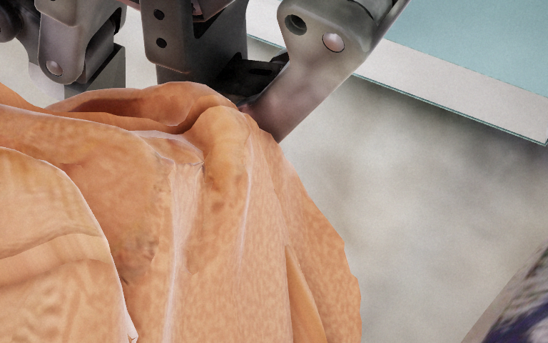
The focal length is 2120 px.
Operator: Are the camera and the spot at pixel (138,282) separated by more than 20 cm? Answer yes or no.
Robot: yes
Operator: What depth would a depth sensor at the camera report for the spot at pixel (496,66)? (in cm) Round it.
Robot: 65
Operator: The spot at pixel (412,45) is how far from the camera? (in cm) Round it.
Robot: 65
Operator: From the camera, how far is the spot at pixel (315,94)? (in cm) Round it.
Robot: 50
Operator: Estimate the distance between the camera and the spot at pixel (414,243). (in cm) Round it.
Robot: 65
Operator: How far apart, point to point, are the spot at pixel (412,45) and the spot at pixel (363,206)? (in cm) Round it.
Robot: 5
